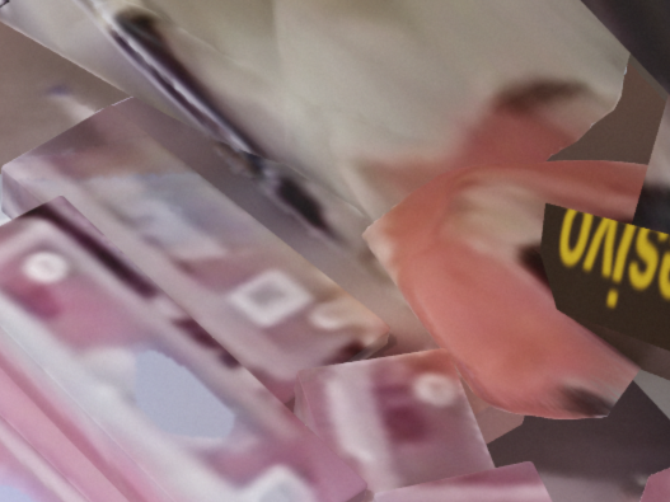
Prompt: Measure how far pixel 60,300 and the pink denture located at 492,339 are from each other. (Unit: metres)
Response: About 0.069 metres

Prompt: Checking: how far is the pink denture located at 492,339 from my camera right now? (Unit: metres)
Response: About 0.362 metres

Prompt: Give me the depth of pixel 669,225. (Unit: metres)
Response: About 0.366 metres

